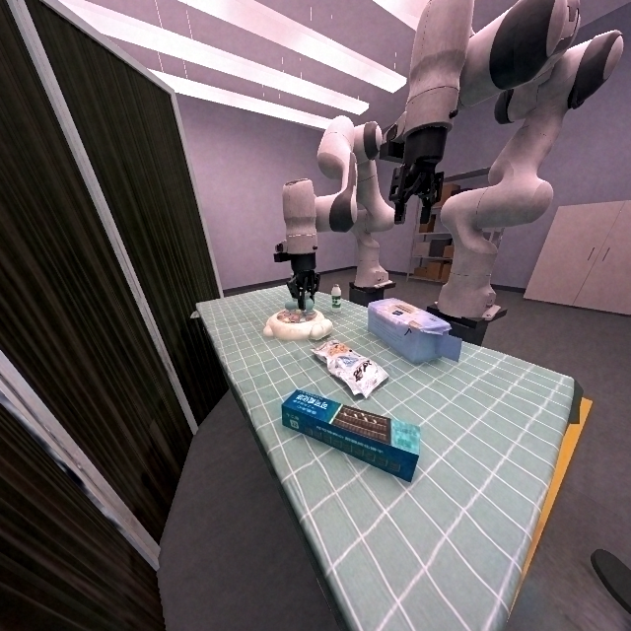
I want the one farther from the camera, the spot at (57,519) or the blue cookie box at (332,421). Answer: The spot at (57,519).
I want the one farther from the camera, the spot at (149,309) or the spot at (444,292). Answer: The spot at (149,309).
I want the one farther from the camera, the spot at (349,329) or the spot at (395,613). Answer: The spot at (349,329).
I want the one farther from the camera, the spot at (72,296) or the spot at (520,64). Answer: The spot at (72,296).
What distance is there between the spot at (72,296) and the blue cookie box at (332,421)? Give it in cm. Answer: 77.1 cm.
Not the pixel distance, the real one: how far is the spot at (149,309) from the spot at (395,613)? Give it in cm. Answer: 108.6 cm.
